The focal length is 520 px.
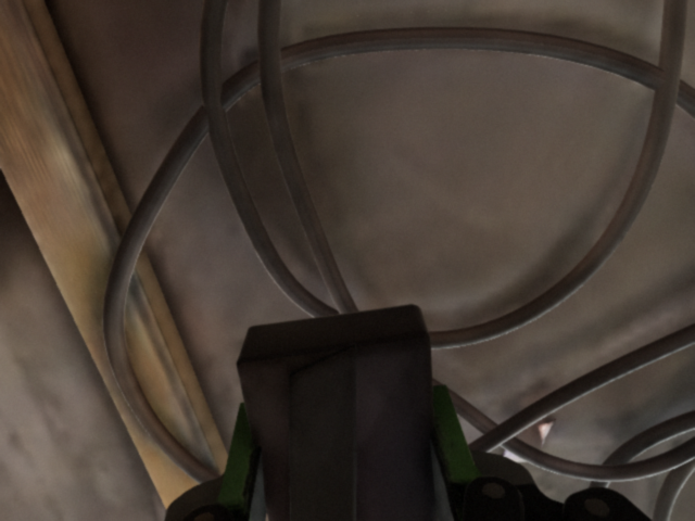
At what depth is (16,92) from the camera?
19.2 cm

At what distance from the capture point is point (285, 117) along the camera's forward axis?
0.206m

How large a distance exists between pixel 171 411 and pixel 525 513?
183mm

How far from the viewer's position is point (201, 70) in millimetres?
198

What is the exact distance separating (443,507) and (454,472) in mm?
10

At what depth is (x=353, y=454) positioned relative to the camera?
0.129 meters

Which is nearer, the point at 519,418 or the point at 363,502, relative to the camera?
the point at 363,502

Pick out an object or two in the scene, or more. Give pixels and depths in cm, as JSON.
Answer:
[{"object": "coiled black cable", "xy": [672, 52], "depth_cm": 20.8}]

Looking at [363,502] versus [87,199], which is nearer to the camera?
[363,502]

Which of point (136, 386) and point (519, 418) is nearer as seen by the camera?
point (136, 386)

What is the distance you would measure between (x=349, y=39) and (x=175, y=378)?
16.6 cm

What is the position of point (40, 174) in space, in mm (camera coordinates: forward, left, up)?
(202, 120, 34)

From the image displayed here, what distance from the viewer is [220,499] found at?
0.114 meters

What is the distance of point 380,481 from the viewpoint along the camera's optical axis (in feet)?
0.436

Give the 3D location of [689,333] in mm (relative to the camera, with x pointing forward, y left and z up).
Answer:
(244, -161, -35)

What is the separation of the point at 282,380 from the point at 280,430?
0.014 m

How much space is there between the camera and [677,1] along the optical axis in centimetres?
20.5

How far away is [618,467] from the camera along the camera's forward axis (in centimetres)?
28.1
